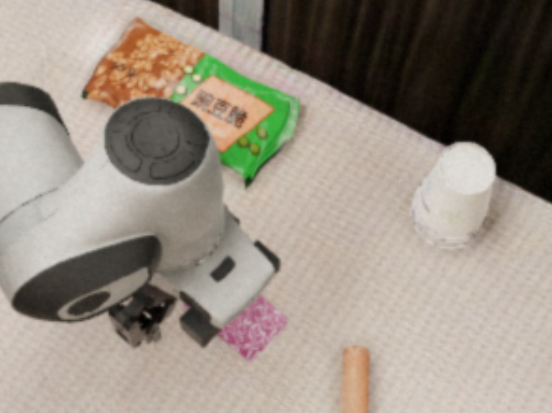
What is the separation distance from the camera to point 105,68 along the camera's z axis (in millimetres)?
1248

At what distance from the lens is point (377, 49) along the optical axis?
1.413 m

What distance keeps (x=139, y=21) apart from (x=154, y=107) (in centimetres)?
45.0

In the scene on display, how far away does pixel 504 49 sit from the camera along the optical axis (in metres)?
1.383

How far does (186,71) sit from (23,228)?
0.436 meters

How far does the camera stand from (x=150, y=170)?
0.817 meters

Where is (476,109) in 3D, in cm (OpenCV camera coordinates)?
(24.4, -11.9, 151.6)

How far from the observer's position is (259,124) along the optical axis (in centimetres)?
122.0

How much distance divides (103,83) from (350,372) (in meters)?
0.383

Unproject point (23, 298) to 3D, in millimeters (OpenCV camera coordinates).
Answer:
(-171, 62, 837)

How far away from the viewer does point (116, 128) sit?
824 mm

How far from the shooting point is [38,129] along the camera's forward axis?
867mm

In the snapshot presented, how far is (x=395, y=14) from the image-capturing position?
52.84 inches

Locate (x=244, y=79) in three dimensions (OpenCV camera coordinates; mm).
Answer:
(-32, -127, 1240)

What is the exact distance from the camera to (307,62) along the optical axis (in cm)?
147.3
